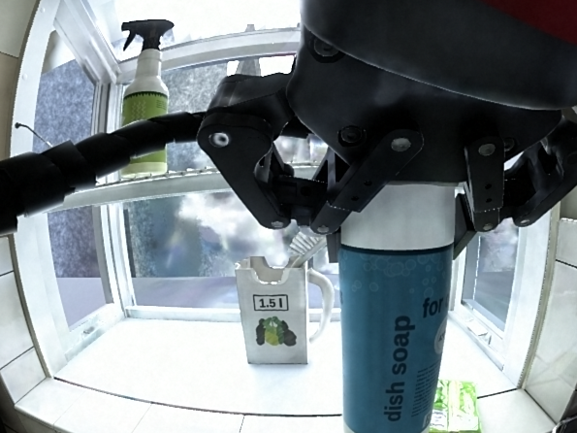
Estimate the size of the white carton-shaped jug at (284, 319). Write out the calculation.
True size ≈ 17.8 cm
Opposite edges: (283, 267), (286, 364)
Apparent size = √((286 - 283)² + (364 - 267)²) = 97 px
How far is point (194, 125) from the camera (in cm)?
8.7
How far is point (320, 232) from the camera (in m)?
0.122
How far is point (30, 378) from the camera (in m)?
0.310
